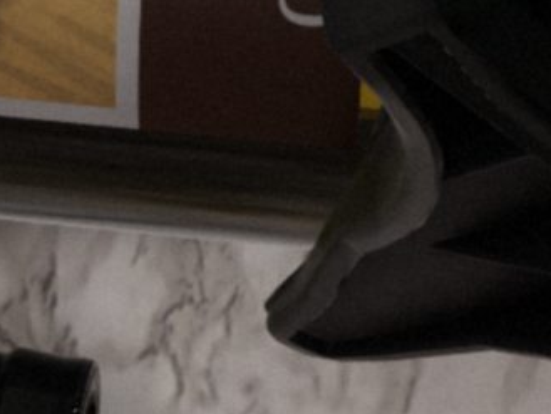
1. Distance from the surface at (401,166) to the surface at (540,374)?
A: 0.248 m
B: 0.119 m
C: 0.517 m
A
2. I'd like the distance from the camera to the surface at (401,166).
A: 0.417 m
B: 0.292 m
B
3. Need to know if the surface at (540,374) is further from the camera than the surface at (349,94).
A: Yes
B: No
A
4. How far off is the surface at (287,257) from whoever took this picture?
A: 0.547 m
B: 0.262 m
A
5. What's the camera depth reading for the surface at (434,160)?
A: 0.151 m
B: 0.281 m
B
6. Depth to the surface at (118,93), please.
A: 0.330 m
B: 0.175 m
A
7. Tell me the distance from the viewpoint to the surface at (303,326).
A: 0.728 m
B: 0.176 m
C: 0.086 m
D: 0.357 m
D
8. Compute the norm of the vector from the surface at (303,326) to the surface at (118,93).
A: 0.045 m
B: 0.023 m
A
